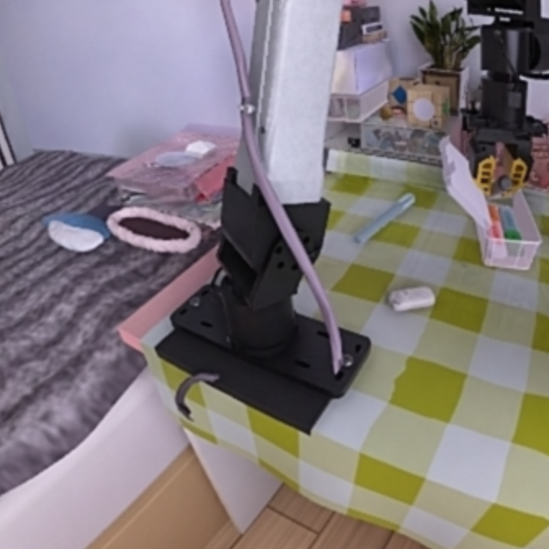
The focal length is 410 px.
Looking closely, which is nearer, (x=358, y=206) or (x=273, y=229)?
(x=273, y=229)

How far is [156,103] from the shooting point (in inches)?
41.14

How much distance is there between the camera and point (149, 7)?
0.852m

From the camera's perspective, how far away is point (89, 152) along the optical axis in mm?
1376

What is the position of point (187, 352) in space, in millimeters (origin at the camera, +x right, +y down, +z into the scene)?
(-84, 76, 388)

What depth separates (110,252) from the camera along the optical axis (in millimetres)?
780

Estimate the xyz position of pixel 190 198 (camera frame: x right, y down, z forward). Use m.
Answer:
(-0.157, -0.142, 0.746)

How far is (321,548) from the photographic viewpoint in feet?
2.756

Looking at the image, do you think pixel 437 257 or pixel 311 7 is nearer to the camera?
pixel 311 7

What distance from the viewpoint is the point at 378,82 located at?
2.001ft

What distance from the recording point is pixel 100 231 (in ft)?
2.534

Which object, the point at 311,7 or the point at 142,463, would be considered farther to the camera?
the point at 142,463

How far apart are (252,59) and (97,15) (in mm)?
1037

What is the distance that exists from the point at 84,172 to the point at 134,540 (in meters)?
1.084

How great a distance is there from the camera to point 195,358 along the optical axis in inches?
14.98

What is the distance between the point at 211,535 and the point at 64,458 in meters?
0.575

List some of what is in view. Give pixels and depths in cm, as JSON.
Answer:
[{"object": "plastic storage box", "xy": [505, 247], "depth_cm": 42.1}, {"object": "white box", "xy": [350, 75], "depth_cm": 53.8}, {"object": "pink folder", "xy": [227, 149], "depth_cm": 87.5}, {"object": "green plant", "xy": [432, 75], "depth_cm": 57.1}]

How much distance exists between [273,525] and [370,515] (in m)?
0.688
